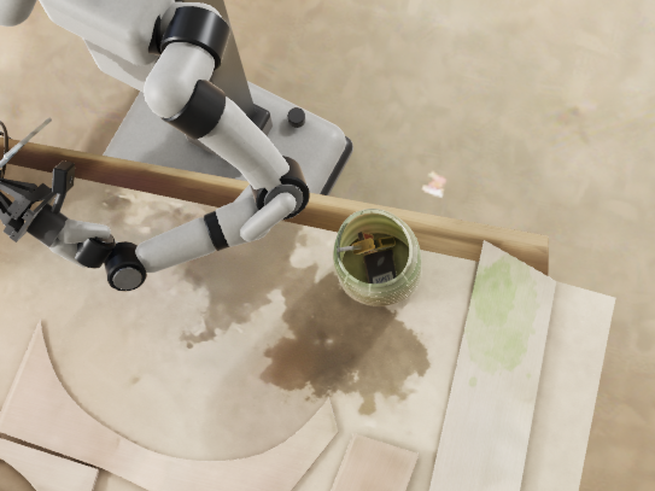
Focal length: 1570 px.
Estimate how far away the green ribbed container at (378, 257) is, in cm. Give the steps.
True size ≈ 15.2 cm
Endpoints: (332, 257), (420, 257)
Size in the image = 420 − 332 = 88 px
Depth = focal length × true size ÷ size in the image = 1570 × 15.2 ÷ 88 = 271.2 cm
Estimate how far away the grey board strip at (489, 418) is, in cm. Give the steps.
True size ≈ 15.4 cm
Endpoints: (446, 409), (530, 427)
Size in the image = √((530 − 446)² + (427 − 409)²) = 86 px
Depth = focal length × true size ÷ size in the image = 1570 × 15.4 ÷ 86 = 281.1 cm
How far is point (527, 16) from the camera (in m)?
3.802
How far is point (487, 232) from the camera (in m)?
2.924
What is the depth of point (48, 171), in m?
2.971
